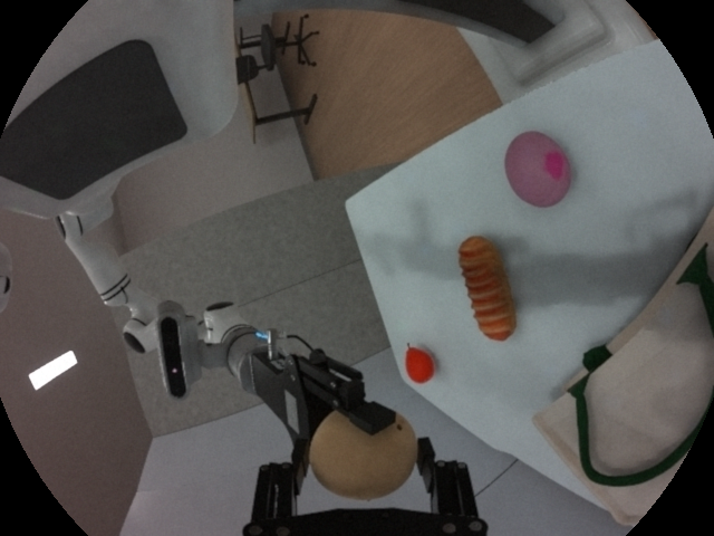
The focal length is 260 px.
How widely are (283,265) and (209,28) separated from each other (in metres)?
1.008

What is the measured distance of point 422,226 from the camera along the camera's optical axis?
42.9 cm

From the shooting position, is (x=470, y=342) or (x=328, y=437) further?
(x=470, y=342)

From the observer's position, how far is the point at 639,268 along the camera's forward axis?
12.9cm

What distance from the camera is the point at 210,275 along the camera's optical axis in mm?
960

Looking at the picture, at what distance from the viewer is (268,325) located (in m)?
0.990

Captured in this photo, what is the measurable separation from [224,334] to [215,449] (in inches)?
28.89

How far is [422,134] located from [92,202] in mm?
1484

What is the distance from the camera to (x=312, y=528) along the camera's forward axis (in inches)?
2.37

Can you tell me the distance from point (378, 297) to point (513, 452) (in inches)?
21.03

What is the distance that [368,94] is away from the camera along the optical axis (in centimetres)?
158.8

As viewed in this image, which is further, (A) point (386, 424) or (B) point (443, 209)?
(B) point (443, 209)

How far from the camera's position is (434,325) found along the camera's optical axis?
506 millimetres

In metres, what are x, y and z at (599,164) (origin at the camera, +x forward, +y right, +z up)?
(0.140, 0.204, 0.087)

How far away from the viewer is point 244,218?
3.324ft

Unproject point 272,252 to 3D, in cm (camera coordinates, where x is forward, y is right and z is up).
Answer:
(104.8, -35.0, 6.3)

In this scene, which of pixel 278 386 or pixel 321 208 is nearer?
pixel 278 386
